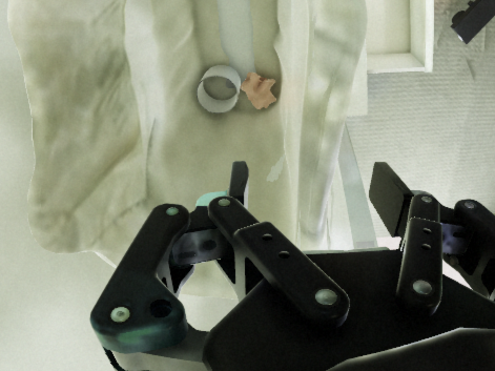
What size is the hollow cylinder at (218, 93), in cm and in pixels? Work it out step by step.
Real span ≈ 6.3 cm
Edges: (218, 65), (218, 113)
Apparent span = 113 - 65 = 48 px
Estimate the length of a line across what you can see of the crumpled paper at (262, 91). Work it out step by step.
Real span ≈ 4.9 cm
Edges: (248, 72), (271, 102)
Apparent span = √((271 - 248)² + (102 - 72)²) = 38 px
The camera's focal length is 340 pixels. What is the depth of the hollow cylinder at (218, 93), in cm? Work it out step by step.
Distance from the camera = focal length × real span / apparent span = 340 × 6.3 / 48 = 44.6 cm
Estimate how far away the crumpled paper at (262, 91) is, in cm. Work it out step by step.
Distance from the camera = focal length × real span / apparent span = 340 × 4.9 / 38 = 43.8 cm
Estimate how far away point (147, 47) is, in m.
0.28
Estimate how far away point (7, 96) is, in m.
0.21
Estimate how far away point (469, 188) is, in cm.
132.6
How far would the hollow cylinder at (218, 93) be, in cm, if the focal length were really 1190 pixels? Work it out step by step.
Distance from the camera = focal length × real span / apparent span = 1190 × 6.3 / 48 = 156.2 cm
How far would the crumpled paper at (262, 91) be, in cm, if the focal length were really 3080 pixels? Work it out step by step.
Distance from the camera = focal length × real span / apparent span = 3080 × 4.9 / 38 = 397.2 cm
